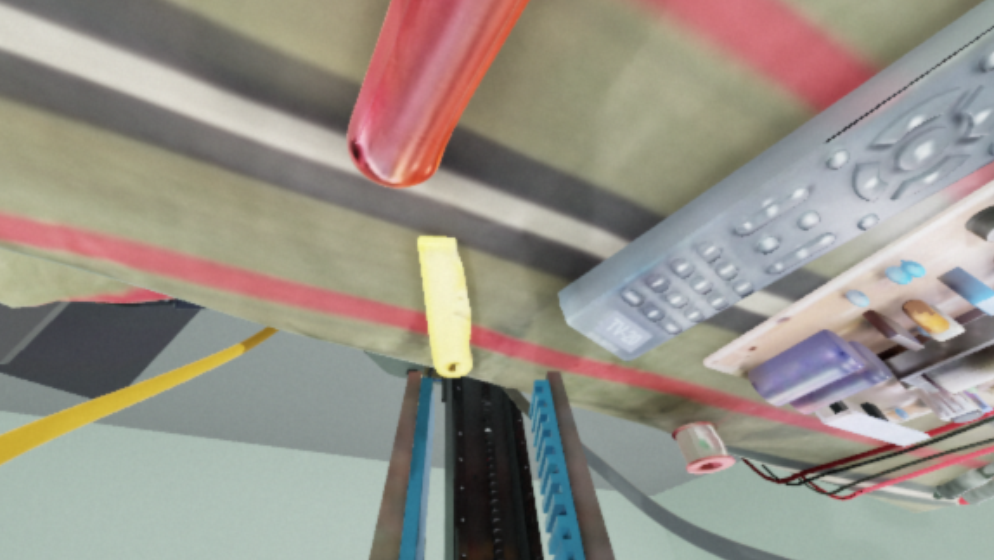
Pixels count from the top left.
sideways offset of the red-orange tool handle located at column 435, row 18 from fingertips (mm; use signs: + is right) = -10
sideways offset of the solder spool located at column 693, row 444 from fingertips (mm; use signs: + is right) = 140
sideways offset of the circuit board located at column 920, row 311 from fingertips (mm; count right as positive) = 182
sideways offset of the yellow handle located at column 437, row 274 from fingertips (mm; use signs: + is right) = -16
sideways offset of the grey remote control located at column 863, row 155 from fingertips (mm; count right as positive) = 100
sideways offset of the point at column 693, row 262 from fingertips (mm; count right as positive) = 68
